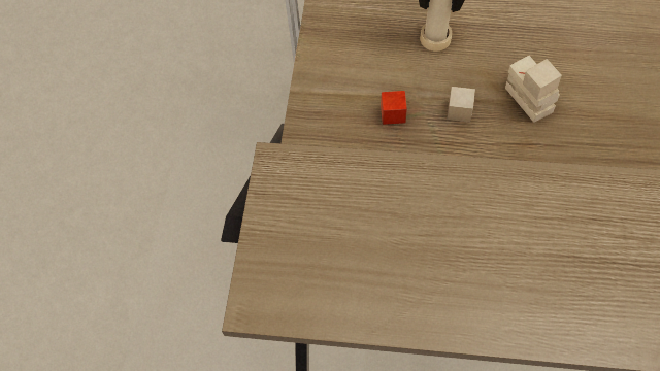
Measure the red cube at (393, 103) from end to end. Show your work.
Real size ≈ 3.9 cm
Opposite edges: (393, 91), (394, 123)
Size in the image = √((394 - 393)² + (123 - 91)²) = 32 px
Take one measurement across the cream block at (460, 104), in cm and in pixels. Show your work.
Real size ≈ 4.2 cm
Opposite edges: (458, 121), (463, 87)
Size in the image = √((463 - 458)² + (121 - 87)²) = 34 px
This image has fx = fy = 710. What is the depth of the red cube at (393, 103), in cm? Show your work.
Depth = focal length × real size / size in the image = 710 × 3.9 / 32 = 86.5 cm
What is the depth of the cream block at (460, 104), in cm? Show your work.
Depth = focal length × real size / size in the image = 710 × 4.2 / 34 = 87.7 cm
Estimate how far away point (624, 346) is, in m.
0.616
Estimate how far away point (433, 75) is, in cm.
92.7
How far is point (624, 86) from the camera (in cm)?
90.6
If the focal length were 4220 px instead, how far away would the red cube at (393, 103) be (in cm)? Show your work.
Depth = focal length × real size / size in the image = 4220 × 3.9 / 32 = 514.3 cm
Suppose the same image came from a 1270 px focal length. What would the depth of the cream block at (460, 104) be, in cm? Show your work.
Depth = focal length × real size / size in the image = 1270 × 4.2 / 34 = 156.9 cm
